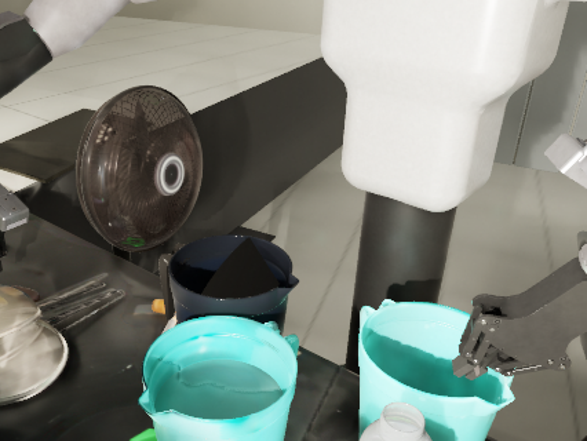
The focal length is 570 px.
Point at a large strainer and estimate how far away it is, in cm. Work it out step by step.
Location: (21, 356)
Opposite edges: (20, 329), (42, 390)
Size in the image = √((42 − 20)² + (390 − 329)²) = 65 px
Actual size ≈ 9.3 cm
Distance from the camera = focal length × actual size / size in the image = 570 × 9.3 / 65 = 81.6 cm
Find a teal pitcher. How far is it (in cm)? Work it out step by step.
Location: (196, 394)
Opposite edges: (142, 378), (296, 378)
Size in the image = 296 − 142 = 154 px
Actual size ≈ 15.6 cm
Distance from the camera = focal length × actual size / size in the image = 570 × 15.6 / 154 = 57.7 cm
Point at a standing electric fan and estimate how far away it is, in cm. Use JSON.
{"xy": [135, 181], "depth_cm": 104.8}
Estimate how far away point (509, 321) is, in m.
0.44
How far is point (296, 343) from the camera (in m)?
0.63
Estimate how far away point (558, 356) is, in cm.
45.4
